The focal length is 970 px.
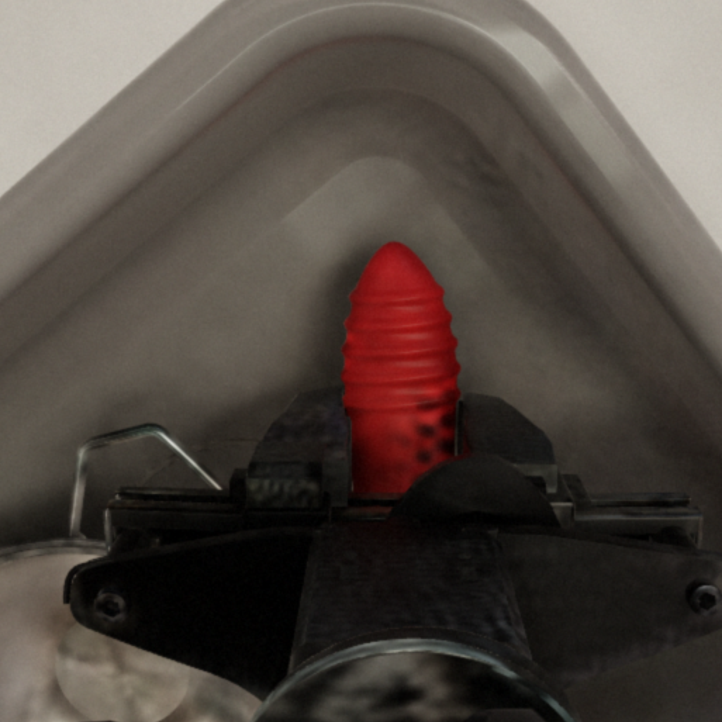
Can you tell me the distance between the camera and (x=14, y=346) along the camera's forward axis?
20.7 cm

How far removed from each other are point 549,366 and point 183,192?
91mm

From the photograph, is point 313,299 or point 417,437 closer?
point 417,437

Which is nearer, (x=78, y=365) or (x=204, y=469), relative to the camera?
(x=204, y=469)

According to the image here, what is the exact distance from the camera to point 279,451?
16.4cm

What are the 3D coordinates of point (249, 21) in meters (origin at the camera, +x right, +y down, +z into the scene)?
(-0.017, -0.051, 0.147)

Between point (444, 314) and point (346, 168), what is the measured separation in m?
0.044

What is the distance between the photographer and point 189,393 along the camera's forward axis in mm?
226

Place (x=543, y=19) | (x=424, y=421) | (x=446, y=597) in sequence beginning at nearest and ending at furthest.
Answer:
1. (x=446, y=597)
2. (x=543, y=19)
3. (x=424, y=421)

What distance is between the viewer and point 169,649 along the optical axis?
0.147 m

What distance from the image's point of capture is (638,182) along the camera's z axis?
15.1 centimetres

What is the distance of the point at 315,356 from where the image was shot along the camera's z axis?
22.3 cm

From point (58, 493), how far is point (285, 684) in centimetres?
14.9

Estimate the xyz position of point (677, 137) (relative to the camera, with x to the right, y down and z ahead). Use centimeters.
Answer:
(5.1, -3.6, 15.6)

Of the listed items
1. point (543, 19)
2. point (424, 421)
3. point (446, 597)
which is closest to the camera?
point (446, 597)

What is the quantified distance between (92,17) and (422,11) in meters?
0.052

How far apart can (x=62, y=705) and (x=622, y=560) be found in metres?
0.164

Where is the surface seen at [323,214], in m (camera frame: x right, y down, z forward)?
(-0.008, -0.032, 0.215)

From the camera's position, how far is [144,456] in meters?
0.230

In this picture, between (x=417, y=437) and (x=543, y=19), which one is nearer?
(x=543, y=19)

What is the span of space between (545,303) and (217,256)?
2.92 inches

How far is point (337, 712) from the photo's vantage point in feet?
0.322

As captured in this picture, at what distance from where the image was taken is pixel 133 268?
0.212 meters
